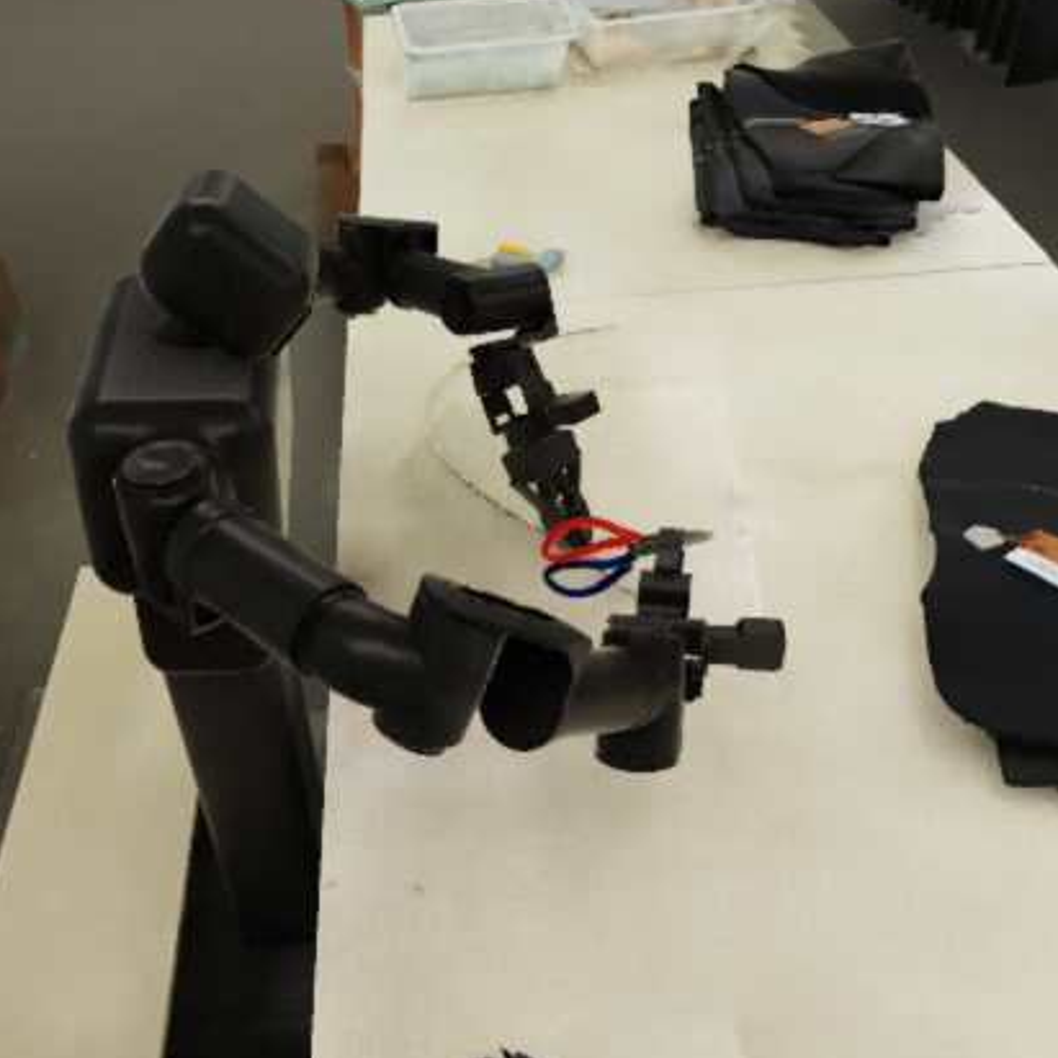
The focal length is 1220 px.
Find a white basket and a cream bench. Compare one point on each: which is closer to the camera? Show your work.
White basket: pixel (451, 75), depth ≈ 282.1 cm
Cream bench: pixel (78, 940), depth ≈ 158.6 cm
Depths: 158.6 < 282.1
Closer to the camera: cream bench
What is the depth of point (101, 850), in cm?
169.3
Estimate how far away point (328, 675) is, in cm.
92.6
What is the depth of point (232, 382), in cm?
114.8
